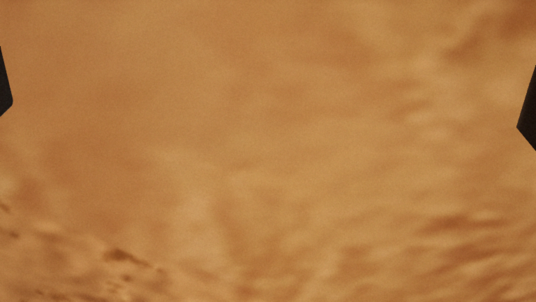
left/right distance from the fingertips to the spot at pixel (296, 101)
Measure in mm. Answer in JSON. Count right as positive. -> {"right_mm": 9}
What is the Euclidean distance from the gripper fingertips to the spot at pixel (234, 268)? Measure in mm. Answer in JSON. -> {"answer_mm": 188}
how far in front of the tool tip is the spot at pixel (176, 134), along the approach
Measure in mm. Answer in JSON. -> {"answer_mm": 114}
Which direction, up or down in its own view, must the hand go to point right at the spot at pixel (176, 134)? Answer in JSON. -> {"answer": "down"}
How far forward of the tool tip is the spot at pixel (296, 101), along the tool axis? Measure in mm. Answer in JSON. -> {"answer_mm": 114}
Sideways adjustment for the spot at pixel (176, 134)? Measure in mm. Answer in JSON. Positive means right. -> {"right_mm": -41}
